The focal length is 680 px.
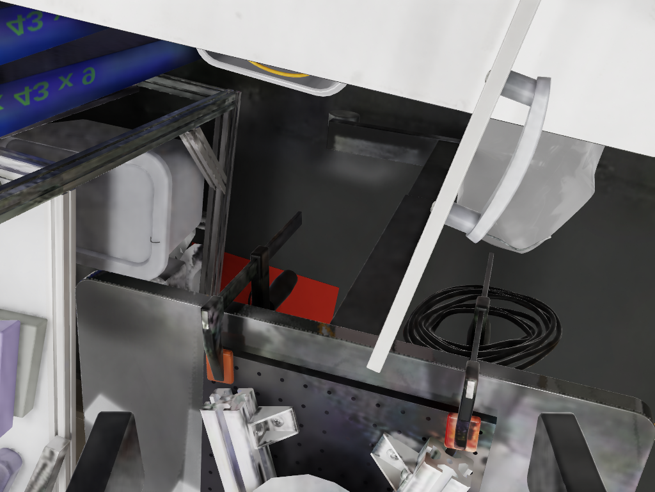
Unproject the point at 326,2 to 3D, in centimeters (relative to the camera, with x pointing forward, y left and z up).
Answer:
(75.3, 0.1, 27.1)

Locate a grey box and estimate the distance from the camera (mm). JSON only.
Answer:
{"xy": [29, 369], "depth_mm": 1249}

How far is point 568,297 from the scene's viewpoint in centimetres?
172.1

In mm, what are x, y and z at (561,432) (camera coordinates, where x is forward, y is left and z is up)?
(137, -48, -38)

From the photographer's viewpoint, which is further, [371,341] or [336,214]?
[336,214]

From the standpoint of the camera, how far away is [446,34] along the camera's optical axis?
730 mm

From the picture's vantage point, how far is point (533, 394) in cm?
63.4

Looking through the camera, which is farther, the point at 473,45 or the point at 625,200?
the point at 625,200

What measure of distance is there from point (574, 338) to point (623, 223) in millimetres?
333

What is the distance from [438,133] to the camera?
5.439 ft

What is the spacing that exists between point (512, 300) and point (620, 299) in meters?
1.043

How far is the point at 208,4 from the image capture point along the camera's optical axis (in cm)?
79.2

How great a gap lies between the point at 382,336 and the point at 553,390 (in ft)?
0.972

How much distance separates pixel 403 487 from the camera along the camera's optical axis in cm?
66.5

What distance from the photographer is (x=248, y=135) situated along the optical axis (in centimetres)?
180.5

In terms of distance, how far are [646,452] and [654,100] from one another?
0.350m

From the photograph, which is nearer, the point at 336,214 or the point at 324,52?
the point at 324,52

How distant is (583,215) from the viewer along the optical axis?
1633mm
